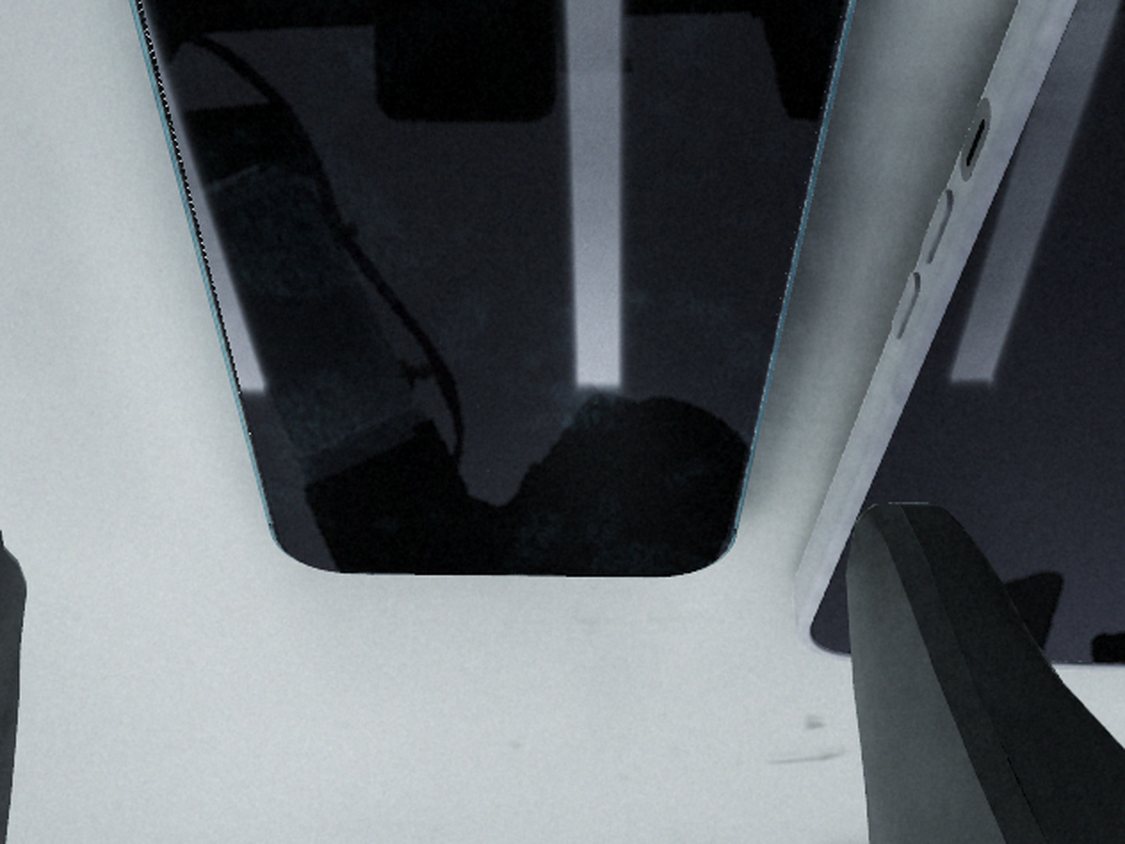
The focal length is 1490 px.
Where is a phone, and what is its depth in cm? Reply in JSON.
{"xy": [509, 100], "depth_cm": 15.5}
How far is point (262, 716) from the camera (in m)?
0.300
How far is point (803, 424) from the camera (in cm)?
21.6
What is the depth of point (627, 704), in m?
0.293
